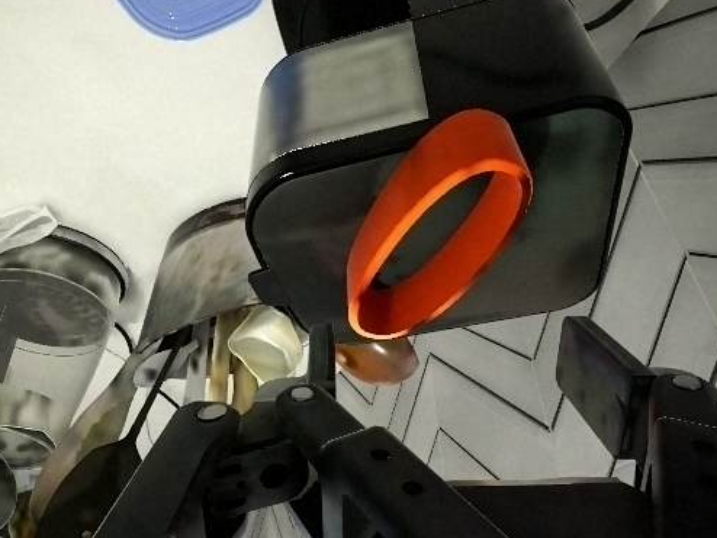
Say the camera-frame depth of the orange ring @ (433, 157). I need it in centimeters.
Estimated at 20.5 centimeters.
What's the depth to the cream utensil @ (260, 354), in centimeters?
51.0 centimeters.
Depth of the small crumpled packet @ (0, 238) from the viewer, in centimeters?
Close to 58.5 centimeters.
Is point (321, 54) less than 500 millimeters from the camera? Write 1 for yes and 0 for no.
1
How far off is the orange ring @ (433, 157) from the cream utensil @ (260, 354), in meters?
That's roughly 0.348 meters.
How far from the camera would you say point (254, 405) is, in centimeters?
12.1 centimeters from the camera.
